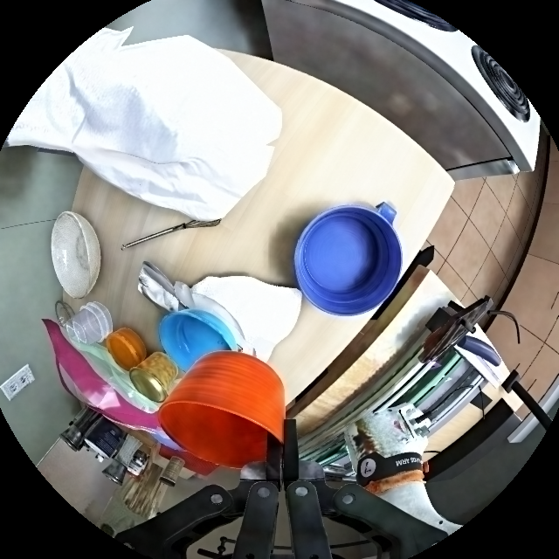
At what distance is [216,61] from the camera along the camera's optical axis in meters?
0.103

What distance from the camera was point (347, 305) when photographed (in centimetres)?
22.1

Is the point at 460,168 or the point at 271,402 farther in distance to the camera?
the point at 460,168

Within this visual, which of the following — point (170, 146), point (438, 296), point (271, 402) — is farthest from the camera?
point (438, 296)

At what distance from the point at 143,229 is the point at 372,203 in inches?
11.73

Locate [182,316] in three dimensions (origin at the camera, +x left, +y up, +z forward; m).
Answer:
(0.131, -0.050, 0.264)

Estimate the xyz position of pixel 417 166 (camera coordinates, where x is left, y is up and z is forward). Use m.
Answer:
(-0.171, 0.139, 0.196)

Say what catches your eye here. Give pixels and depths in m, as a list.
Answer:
- white crumpled sheet (187,103): 0.112 m
- orange-red cup (232,429): 0.126 m
- blue cup (345,257): 0.234 m
- orange cup (127,333): 0.284 m
- gold tin (162,368): 0.271 m
- metal whisk (155,235): 0.243 m

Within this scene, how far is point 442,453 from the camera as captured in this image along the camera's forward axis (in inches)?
17.38

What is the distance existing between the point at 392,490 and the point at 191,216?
1.536 ft

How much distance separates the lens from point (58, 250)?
23.2 centimetres

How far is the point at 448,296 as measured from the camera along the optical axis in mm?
290

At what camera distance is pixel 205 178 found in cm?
17.0

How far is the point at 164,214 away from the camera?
0.786 feet

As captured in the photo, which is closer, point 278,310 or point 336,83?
point 278,310

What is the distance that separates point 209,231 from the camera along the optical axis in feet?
0.795

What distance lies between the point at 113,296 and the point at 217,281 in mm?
217

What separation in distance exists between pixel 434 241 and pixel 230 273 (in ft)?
4.277
